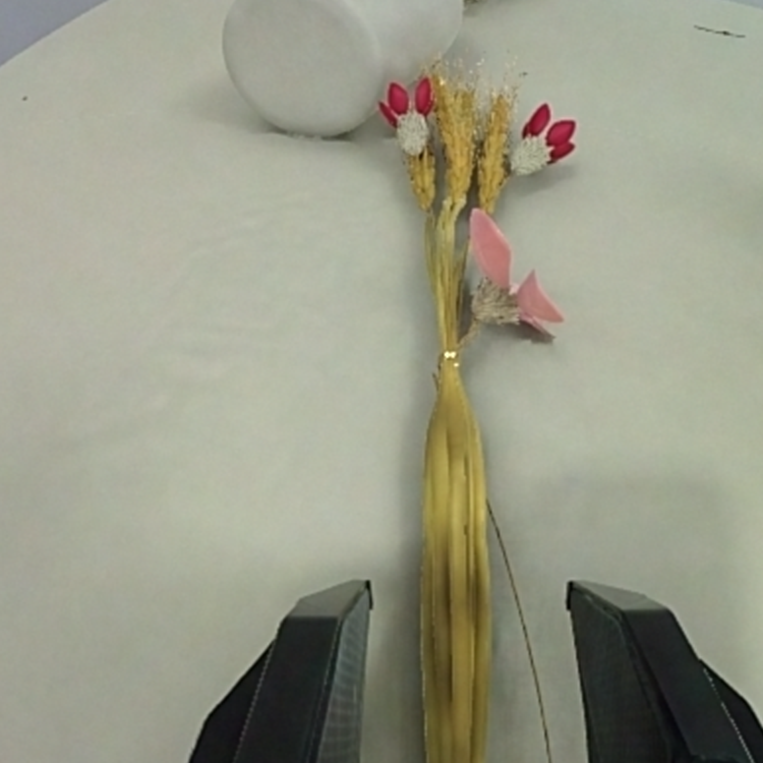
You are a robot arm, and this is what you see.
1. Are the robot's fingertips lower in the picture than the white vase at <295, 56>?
Yes.
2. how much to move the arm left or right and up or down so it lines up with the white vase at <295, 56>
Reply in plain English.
61 mm to the left and 128 mm up, then it's aligned.
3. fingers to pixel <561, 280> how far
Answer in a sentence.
Distance is 122 mm.
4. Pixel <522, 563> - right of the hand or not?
yes
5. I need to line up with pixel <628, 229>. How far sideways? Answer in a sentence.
I'd say 64 mm to the right.
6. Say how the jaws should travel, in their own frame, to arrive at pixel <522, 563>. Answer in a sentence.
The TCP reaches pixel <522, 563> after a tool-frame translation of 13 mm to the right, 14 mm down and 29 mm forward.
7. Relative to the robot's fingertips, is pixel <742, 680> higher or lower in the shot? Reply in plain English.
In the shot, pixel <742, 680> appears lower than the robot's fingertips.
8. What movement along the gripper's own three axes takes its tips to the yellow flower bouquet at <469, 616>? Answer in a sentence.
0 mm to the left, 14 mm down and 9 mm forward to get there.
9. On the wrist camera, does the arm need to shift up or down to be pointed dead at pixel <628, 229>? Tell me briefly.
Up from the camera's view.
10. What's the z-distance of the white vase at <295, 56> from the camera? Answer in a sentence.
It's about 224 mm away.
